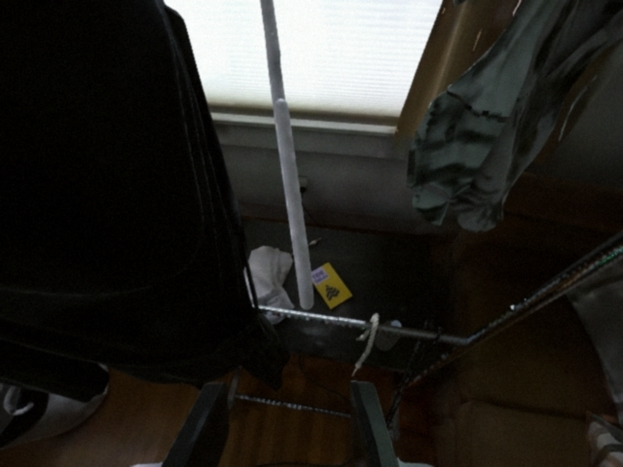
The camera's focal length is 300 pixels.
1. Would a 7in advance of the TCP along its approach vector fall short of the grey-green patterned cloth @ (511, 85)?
No
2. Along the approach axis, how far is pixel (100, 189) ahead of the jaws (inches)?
About 7.9in
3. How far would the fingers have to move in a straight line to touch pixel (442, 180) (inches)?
About 8.4in
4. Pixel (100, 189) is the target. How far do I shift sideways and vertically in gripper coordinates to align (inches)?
Left: 7.7in / up: 2.7in
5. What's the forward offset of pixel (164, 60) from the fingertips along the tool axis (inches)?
About 10.9in
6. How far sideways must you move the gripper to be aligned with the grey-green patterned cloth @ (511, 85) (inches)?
Right: 5.0in
